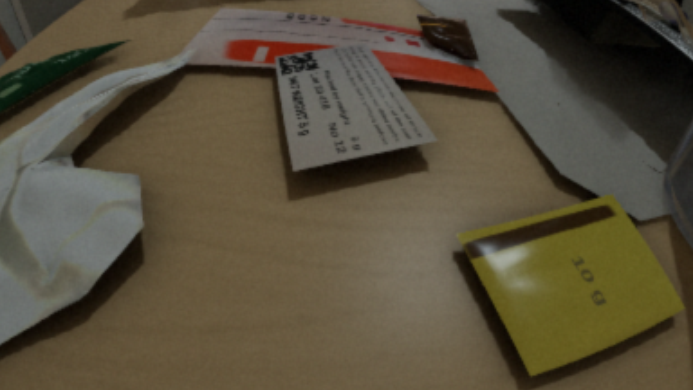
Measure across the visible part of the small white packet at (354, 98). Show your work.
Actual span ~ 5.7 cm
Endpoints: (283, 114), (400, 89)
Span in pixels = sqrt((400 - 283)**2 + (114 - 89)**2) = 120 px
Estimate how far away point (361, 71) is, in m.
0.184
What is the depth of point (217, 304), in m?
0.108
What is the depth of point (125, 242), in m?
0.110
